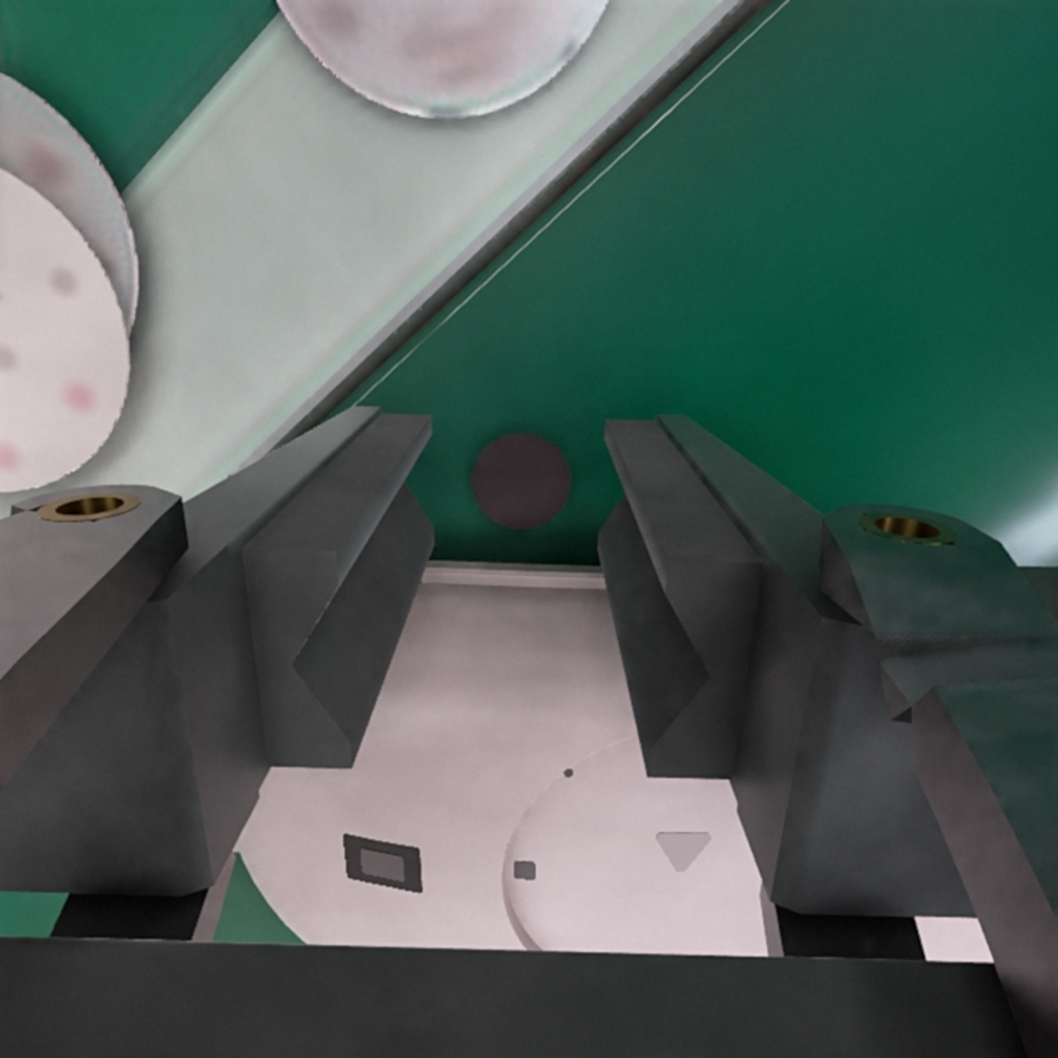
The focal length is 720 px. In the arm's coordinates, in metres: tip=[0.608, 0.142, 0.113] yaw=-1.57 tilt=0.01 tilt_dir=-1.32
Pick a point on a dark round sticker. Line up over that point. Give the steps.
Dark round sticker: at (540, 480)
Spot straight below the gripper: (518, 461)
Error right in the image ≈ 0.004 m
Error up in the image ≈ -0.003 m
Image right, in the arm's axes = (cos(yaw), sin(yaw)) = (cos(-1.57), sin(-1.57)) = (0.001, -1.000)
Image up, in the arm's axes = (-sin(yaw), cos(yaw)) = (1.000, 0.001)
Move = error right * image right + error up * image up = 0.004 * (0.001, -1.000) + (-0.003) * (1.000, 0.001) = (-0.003, -0.004) m
Goal = tip + move = (0.608, 0.142) + (-0.003, -0.004) = (0.605, 0.138) m
Distance to move = sqrt((-0.003)^2 + (-0.004)^2) = 0.005 m
Already lined up (within 0.02 m)? 0.005 < 0.02, so yes
